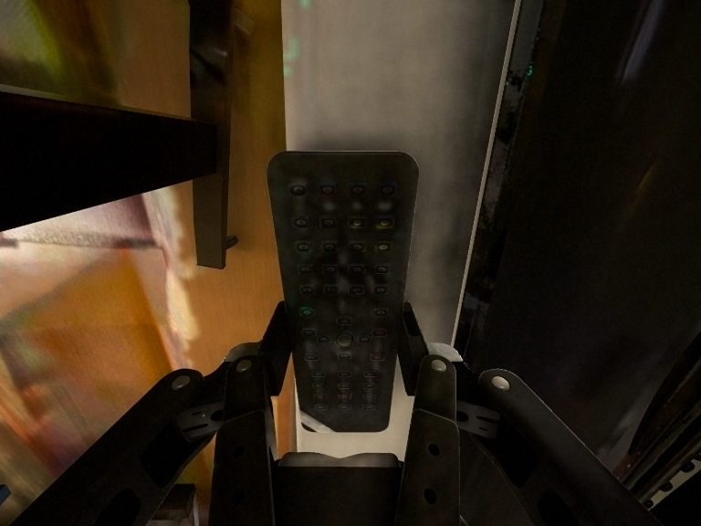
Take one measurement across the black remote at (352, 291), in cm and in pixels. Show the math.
Physical span ~ 5.4 cm
Edges: (282, 291), (405, 291)
Span in the image = 405 - 282 = 123 px
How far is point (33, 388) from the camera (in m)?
0.992
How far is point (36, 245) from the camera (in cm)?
73.5
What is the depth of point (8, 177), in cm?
19.2
